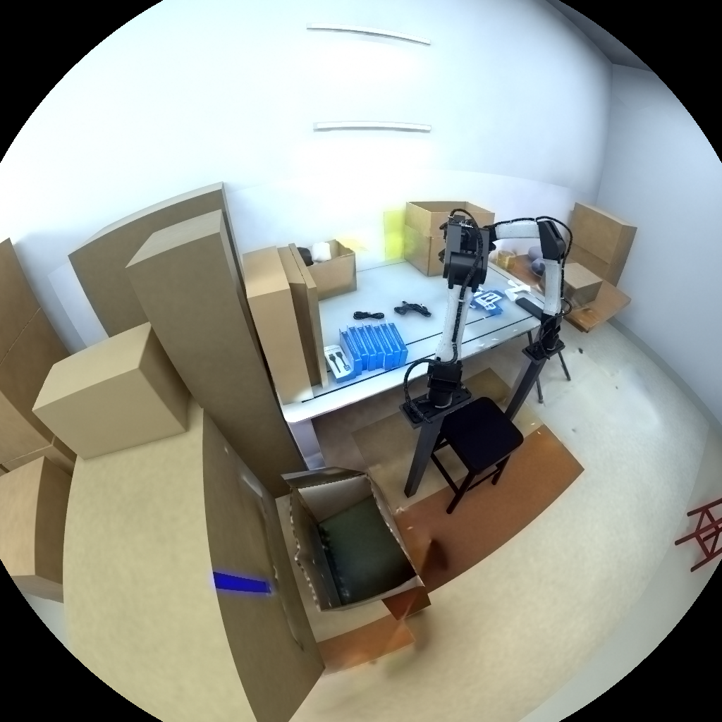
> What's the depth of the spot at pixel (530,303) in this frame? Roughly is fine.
114cm
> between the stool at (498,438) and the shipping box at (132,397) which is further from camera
the stool
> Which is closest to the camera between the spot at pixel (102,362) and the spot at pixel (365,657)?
the spot at pixel (102,362)
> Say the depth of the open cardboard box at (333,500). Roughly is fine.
108cm
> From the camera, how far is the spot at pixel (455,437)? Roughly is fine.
103cm
